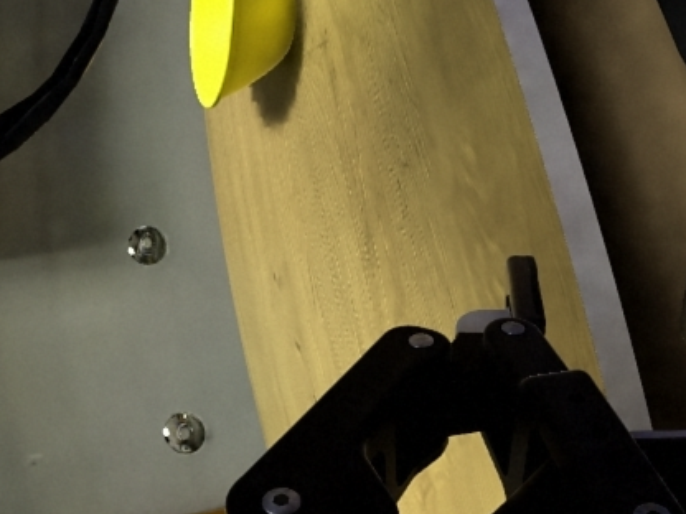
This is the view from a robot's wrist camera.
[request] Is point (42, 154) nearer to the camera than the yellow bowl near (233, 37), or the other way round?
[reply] Should be the yellow bowl near (233, 37).
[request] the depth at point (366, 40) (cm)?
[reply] Looks like 41.6 cm.
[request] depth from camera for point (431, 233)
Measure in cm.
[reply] It's 37.3 cm away.
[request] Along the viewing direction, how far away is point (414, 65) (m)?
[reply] Approximately 0.364 m.
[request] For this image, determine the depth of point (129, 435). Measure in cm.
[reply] That's 107.5 cm.
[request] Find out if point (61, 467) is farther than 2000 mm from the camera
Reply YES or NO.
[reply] NO
